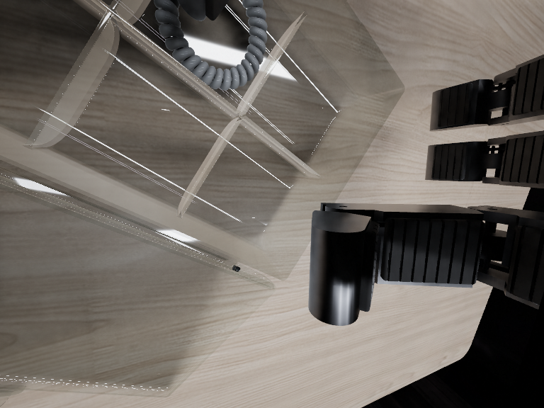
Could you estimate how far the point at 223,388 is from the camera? Its depth is about 0.178 m.
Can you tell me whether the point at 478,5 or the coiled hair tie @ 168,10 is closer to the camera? The coiled hair tie @ 168,10 is the nearer one.
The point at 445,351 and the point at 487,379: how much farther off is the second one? 0.701 m farther.
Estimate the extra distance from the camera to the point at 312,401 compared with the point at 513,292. 0.167 m more distance.
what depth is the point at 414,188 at Close to 0.211 m.
